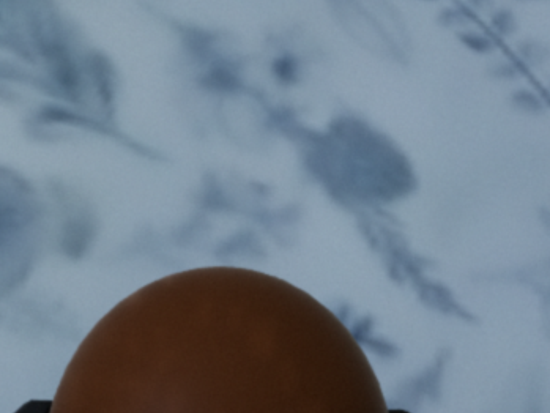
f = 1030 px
Looking at this photo, what's the depth of point [314, 391] (millimetres)?

95 mm

Range to point [141, 385] (millimetres)?

94 mm

Is point [254, 410] less than 40 mm out from the lens?

nope

